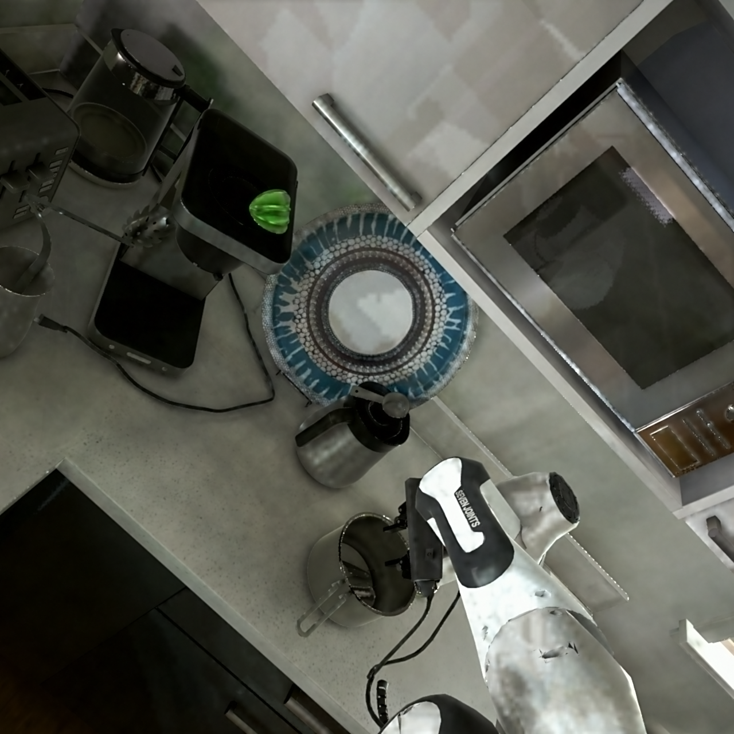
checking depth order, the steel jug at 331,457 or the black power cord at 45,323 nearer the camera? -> the black power cord
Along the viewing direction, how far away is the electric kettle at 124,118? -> 111.4 centimeters
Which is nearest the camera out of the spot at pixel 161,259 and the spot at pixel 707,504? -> the spot at pixel 707,504
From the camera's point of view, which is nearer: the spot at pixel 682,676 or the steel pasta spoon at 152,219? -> the steel pasta spoon at 152,219
